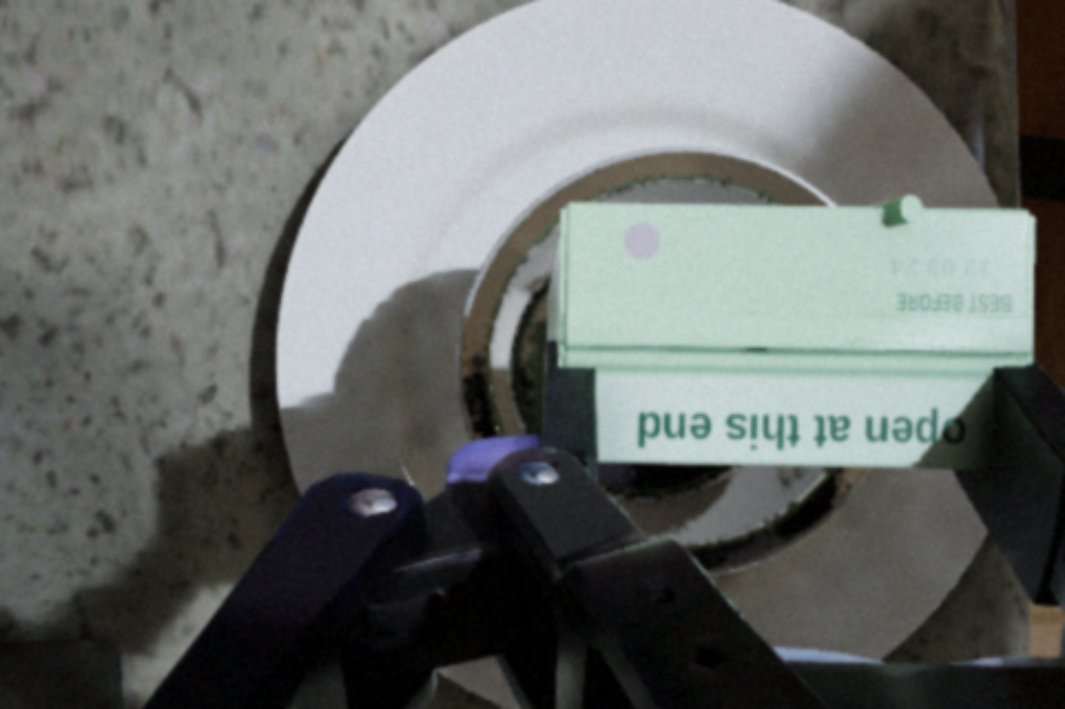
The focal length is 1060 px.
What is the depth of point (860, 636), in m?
0.31
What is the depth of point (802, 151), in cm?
31.7
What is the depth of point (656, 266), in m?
0.15
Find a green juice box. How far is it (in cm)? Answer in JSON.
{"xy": [906, 293], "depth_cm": 14.9}
